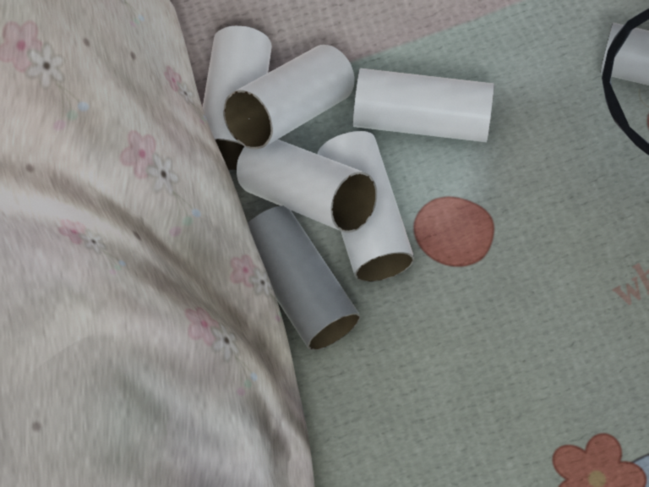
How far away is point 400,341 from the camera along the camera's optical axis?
1280 mm

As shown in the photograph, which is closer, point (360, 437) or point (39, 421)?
point (39, 421)

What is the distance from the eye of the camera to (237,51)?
1.332 metres

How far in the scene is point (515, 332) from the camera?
1287mm

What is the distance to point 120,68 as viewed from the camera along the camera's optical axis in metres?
1.213

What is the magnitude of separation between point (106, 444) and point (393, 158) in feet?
1.141

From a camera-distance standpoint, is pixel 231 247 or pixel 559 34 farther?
pixel 559 34

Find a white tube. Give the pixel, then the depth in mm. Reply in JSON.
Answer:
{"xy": [290, 172], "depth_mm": 1264}

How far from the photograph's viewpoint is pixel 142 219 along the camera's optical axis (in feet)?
3.929

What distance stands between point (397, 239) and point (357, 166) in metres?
0.061

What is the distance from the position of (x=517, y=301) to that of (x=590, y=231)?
7.7 cm

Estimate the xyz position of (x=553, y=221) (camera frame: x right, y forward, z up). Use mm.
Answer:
(164, 1322, 16)

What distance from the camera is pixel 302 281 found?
49.24 inches

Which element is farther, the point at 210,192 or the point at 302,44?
the point at 302,44

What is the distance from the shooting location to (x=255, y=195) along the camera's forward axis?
4.361ft

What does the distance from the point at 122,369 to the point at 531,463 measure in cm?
30.1

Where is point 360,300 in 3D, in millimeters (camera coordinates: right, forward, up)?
(25, 1292, -40)

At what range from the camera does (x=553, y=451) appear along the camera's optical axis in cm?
125.4
